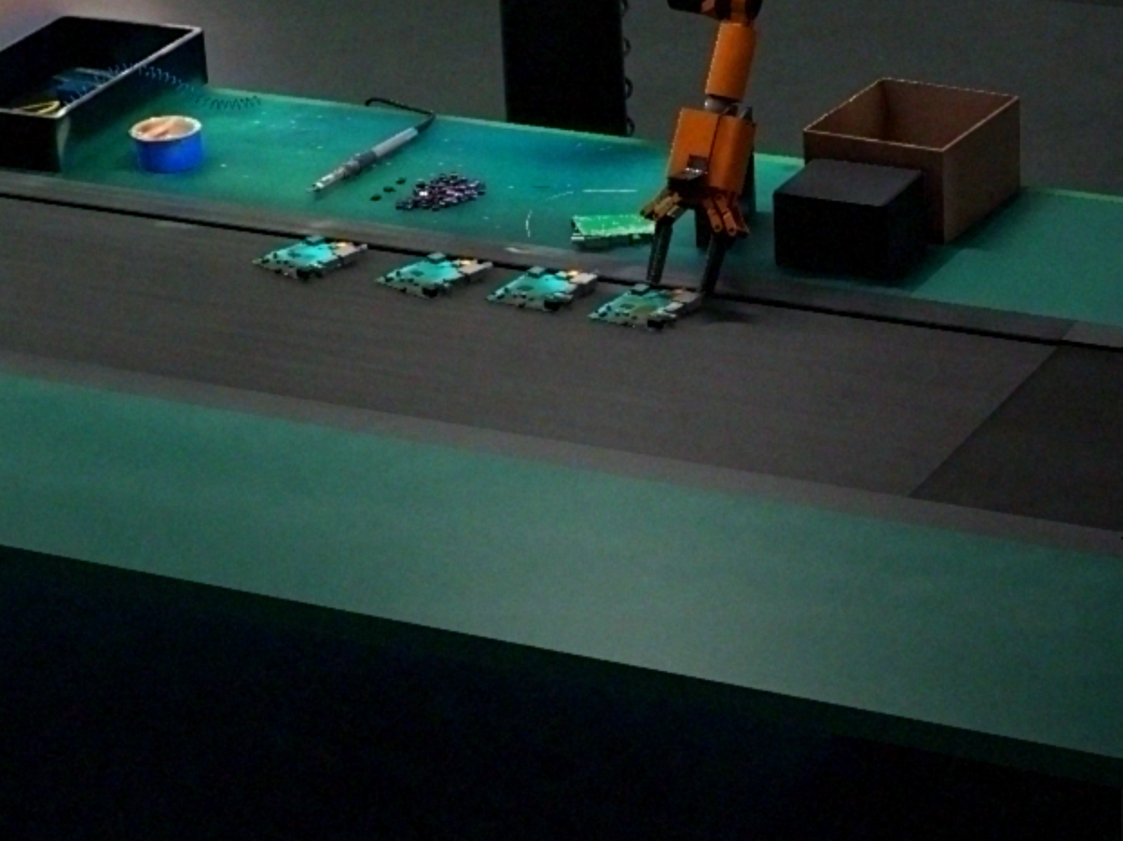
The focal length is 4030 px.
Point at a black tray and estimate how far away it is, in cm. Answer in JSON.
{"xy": [15, 76], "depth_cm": 529.7}
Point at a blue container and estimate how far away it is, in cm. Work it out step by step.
Location: (167, 152)
Edges: (135, 148), (200, 141)
Apparent size = sqrt((200 - 135)^2 + (148 - 141)^2) = 65 px
Actual size: about 8.1 cm
Depth = focal length * actual size / apparent size = 4030 * 8.1 / 65 = 502.2 cm
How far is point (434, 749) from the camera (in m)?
4.97
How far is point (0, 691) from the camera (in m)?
5.20
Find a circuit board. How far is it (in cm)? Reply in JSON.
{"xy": [664, 302], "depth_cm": 451.2}
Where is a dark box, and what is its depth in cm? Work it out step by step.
Location: (861, 232)
Edges: (774, 210), (925, 228)
Apparent size = sqrt((925 - 774)^2 + (228 - 210)^2) = 152 px
Actual size: about 17.9 cm
Depth = focal length * actual size / apparent size = 4030 * 17.9 / 152 = 474.6 cm
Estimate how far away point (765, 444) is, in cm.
414.9
